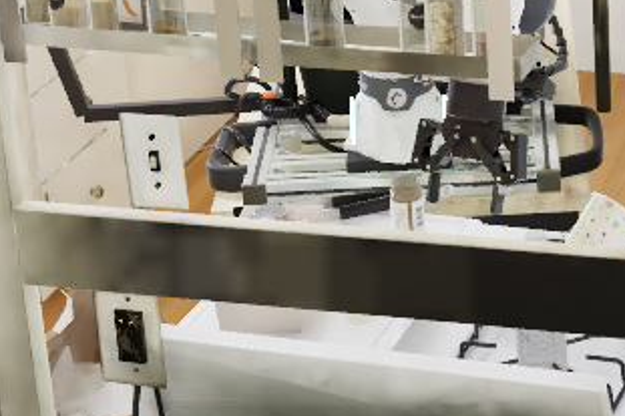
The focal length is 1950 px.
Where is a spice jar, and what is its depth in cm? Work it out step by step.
Pixel: (441, 33)
Edges: (443, 0), (445, 54)
Size in pixels = √((445 − 443)² + (54 − 0)²) = 54 px
True size ≈ 5.9 cm
Depth = focal length × true size ÷ size in pixels = 1950 × 5.9 ÷ 54 = 213.1 cm
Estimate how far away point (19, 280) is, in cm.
232.5
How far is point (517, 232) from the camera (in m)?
2.81
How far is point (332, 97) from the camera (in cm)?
330.3
